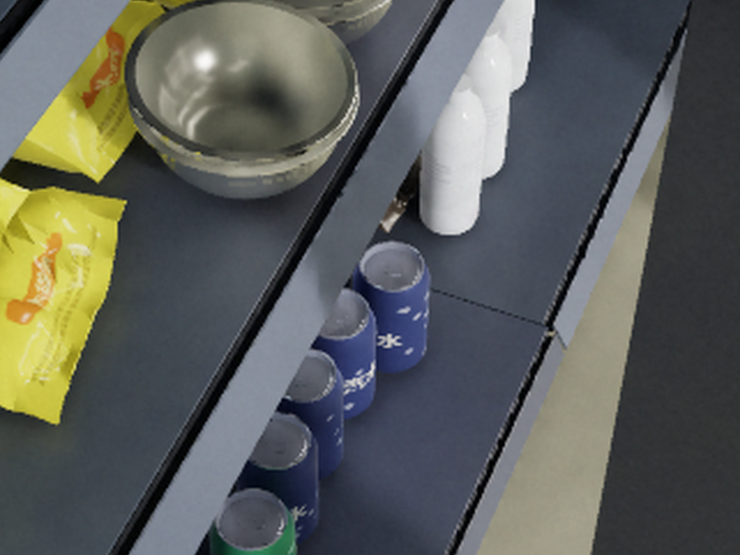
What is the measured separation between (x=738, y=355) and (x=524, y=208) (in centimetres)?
90.5

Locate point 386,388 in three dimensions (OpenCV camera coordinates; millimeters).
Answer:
(14, 98, 1694)

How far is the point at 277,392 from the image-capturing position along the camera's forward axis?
1123 mm

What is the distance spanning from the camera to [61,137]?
1.152 metres

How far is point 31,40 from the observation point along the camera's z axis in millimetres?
707

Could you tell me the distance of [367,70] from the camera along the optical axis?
4.085ft

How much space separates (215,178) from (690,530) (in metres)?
0.338

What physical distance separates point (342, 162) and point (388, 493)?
501mm

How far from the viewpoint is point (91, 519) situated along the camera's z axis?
3.328ft

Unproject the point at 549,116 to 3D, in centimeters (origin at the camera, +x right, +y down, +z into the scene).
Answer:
(18.0, -16.2, 191.8)

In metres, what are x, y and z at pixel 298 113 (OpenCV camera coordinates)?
(-0.044, -0.101, 1.188)

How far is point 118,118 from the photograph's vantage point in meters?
1.178

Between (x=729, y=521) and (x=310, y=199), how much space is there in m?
0.323

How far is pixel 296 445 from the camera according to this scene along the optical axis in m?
1.515

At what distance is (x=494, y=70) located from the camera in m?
1.752

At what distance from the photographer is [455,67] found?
130.2 cm
